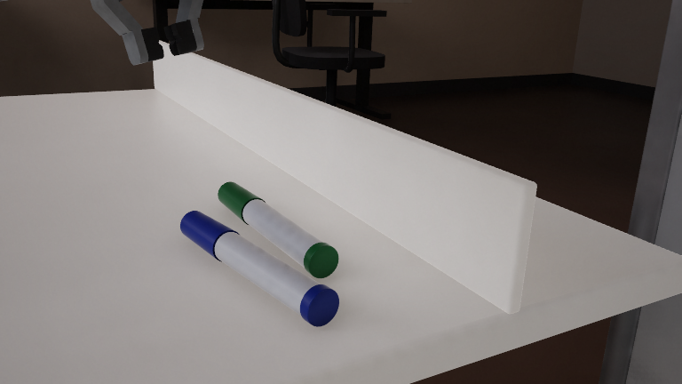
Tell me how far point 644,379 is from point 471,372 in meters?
0.79

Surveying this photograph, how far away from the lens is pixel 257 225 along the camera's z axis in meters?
0.39

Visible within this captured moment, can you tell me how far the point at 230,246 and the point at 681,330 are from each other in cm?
48.4

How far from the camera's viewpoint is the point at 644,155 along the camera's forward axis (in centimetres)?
62.4

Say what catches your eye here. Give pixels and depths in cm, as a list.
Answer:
- blue-capped marker (312, 303): 28.7 cm
- green-capped marker (254, 215): 39.2 cm

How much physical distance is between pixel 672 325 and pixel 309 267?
0.45 m

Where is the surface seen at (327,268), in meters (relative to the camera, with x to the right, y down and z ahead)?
(-0.007, 0.042, 0.342)

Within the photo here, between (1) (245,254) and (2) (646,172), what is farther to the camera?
(2) (646,172)

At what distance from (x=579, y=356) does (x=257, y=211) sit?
1312 millimetres

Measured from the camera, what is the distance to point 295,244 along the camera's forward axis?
350 millimetres

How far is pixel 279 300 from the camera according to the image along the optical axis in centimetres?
30.8

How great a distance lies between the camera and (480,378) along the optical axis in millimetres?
1395

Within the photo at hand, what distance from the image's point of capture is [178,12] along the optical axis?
14.96 inches

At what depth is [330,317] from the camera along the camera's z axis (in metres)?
0.30

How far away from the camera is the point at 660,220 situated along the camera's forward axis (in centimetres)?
61.9

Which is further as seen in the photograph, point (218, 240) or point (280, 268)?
point (218, 240)

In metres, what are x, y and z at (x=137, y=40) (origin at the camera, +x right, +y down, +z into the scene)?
(-0.113, -0.084, 0.350)
